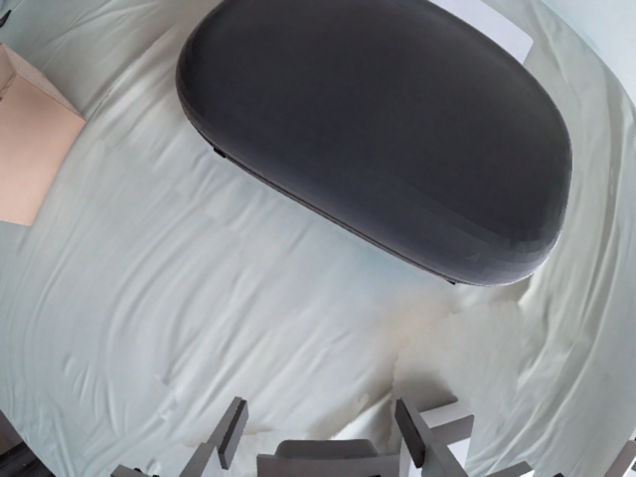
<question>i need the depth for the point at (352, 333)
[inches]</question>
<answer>Around 8.3 in.</answer>
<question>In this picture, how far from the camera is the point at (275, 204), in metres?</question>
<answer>Roughly 0.216 m.</answer>
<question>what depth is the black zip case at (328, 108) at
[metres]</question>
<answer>Somewhere near 0.118 m.</answer>
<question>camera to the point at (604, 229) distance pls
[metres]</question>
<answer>I'd estimate 0.231 m.</answer>
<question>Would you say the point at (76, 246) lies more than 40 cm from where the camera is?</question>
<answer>no</answer>
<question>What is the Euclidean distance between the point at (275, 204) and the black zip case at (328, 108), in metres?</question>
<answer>0.110 m or so.</answer>
